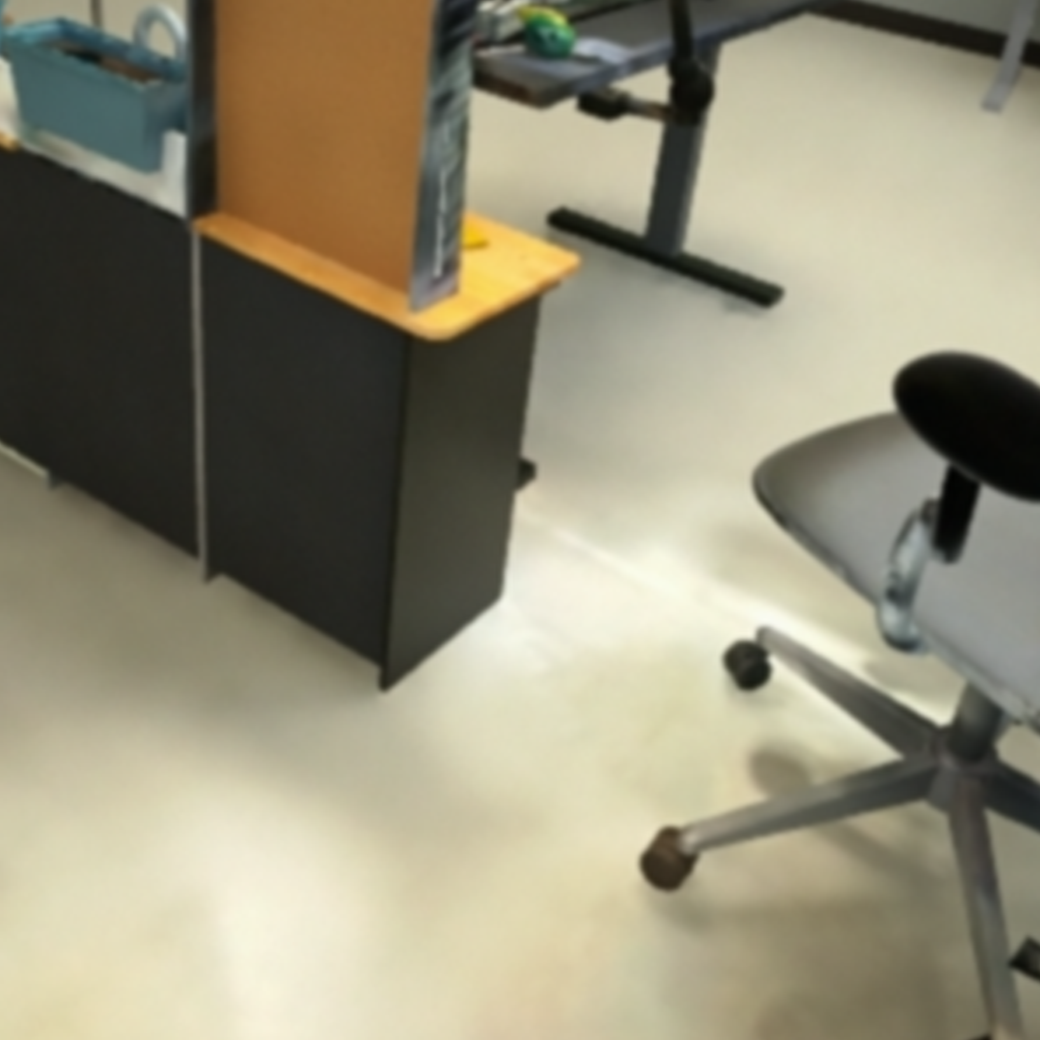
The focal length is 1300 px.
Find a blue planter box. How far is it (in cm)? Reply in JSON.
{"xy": [127, 82], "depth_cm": 150.5}
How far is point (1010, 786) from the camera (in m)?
1.560
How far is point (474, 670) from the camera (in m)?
1.819
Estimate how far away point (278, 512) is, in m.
1.735
